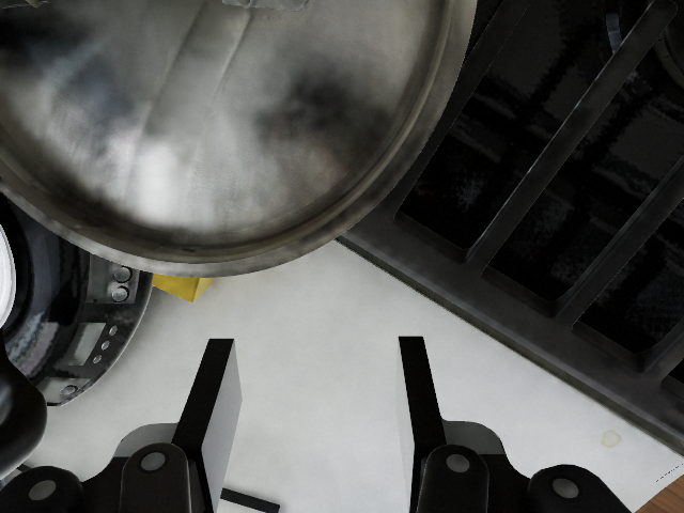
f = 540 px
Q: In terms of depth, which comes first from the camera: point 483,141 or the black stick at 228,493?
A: Point 483,141.
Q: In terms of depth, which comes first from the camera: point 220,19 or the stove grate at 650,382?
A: Point 220,19.
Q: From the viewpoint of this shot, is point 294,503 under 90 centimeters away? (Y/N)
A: Y.
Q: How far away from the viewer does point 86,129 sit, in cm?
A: 18.2 centimeters.
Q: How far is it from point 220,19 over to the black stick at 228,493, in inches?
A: 13.1 inches.
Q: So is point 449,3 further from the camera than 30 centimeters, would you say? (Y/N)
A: N.
